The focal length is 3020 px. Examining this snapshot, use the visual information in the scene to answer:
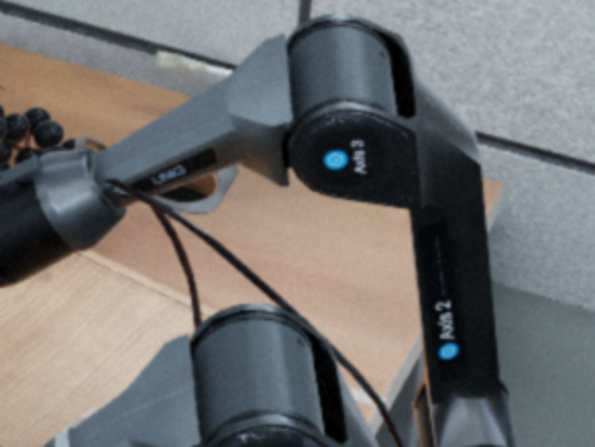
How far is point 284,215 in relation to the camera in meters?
2.254

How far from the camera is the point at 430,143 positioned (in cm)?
167.5

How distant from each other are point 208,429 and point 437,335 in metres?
0.369

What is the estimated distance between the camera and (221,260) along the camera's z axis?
2208 millimetres

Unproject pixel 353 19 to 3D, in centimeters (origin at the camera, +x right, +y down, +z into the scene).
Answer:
(3.1, -11.4, 169.9)

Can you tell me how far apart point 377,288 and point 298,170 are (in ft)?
1.786

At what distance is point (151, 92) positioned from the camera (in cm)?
236.4

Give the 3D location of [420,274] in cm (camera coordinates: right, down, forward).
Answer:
(7.1, 2.9, 174.4)

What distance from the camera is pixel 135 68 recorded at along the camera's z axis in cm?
236.8

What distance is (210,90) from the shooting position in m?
1.693

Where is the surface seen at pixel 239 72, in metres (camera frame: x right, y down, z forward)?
(-0.032, -0.084, 1.692)

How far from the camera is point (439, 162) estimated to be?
1685 millimetres

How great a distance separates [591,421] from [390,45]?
76.4cm

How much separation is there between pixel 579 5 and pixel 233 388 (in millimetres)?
821

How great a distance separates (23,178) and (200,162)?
102 mm

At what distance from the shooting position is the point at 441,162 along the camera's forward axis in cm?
168.6

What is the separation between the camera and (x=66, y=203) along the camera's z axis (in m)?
1.695
